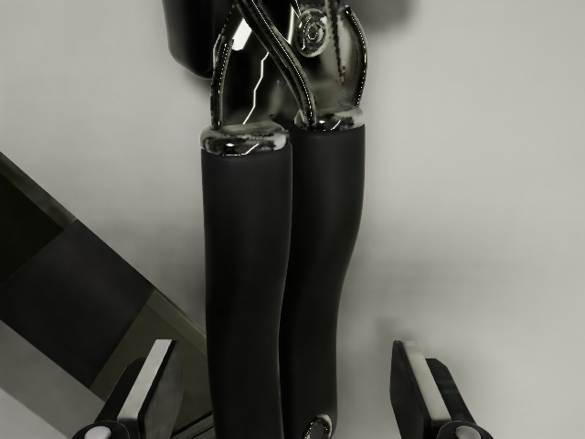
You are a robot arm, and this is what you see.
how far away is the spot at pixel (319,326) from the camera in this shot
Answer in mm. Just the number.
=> 159
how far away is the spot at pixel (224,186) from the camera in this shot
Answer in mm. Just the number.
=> 107
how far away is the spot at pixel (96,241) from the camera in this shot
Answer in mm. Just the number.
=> 421
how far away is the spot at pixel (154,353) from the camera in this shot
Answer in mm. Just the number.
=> 137
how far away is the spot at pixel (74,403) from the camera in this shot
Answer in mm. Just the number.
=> 209
